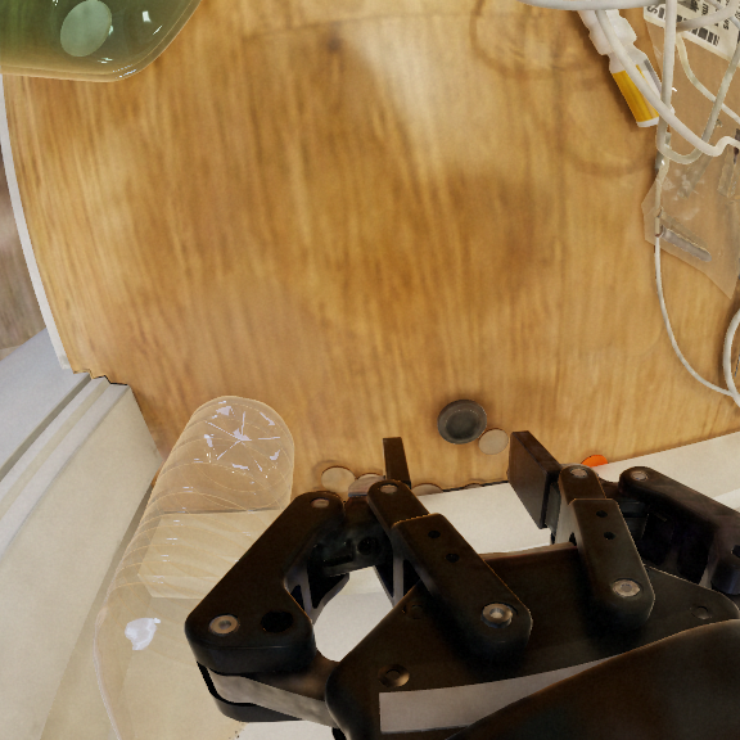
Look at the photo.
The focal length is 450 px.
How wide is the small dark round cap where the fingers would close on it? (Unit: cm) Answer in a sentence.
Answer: The span of the small dark round cap from edge to edge is 2.7 cm.
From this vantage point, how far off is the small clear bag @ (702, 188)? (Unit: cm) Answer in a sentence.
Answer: Along the camera's viewing axis, the small clear bag @ (702, 188) is 17.8 cm out.
